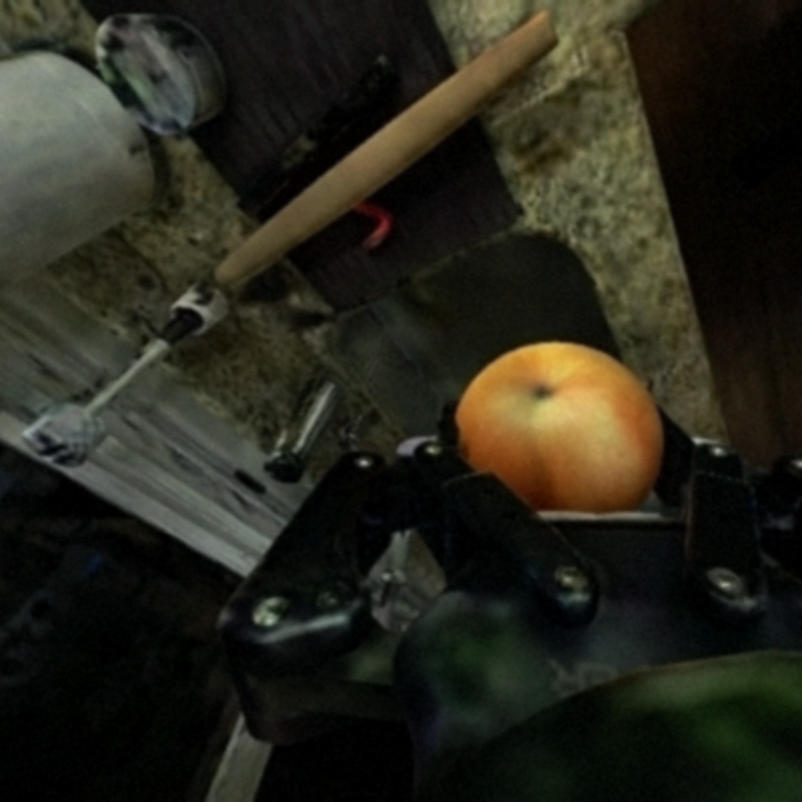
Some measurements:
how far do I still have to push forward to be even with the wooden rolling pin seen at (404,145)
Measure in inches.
Approx. 12.2 inches.
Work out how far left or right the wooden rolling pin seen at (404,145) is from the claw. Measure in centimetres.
I'd say 8.7 centimetres to the left.
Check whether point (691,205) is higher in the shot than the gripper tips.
Yes.
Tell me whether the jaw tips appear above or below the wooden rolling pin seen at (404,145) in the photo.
In the photo, the jaw tips are below the wooden rolling pin seen at (404,145).
